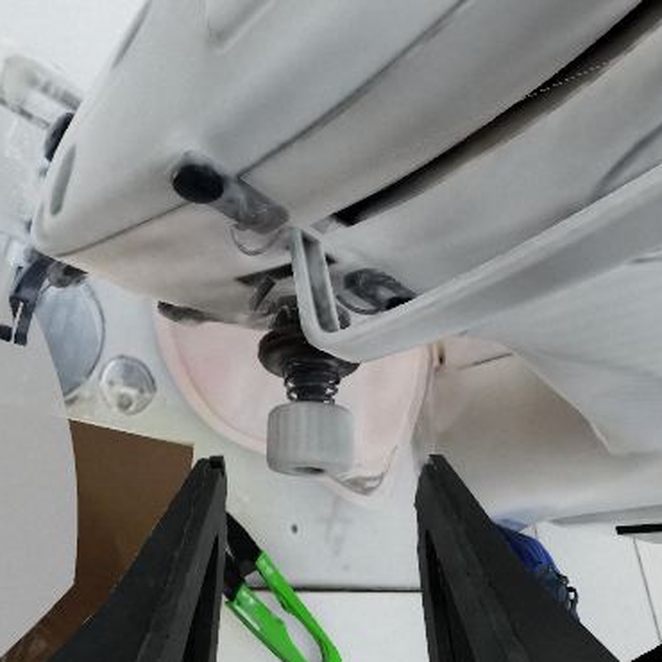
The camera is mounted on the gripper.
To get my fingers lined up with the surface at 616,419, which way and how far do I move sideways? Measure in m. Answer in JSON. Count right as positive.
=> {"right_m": 0.12}
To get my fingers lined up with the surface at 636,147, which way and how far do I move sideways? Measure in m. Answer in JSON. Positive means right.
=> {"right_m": 0.04}
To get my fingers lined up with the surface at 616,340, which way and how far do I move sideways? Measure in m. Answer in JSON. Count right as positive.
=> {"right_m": 0.08}
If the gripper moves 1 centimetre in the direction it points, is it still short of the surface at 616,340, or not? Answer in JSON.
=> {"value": true}
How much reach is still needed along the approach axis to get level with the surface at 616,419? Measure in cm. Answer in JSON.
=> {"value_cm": 7}
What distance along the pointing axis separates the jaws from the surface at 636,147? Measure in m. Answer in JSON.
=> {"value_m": 0.01}
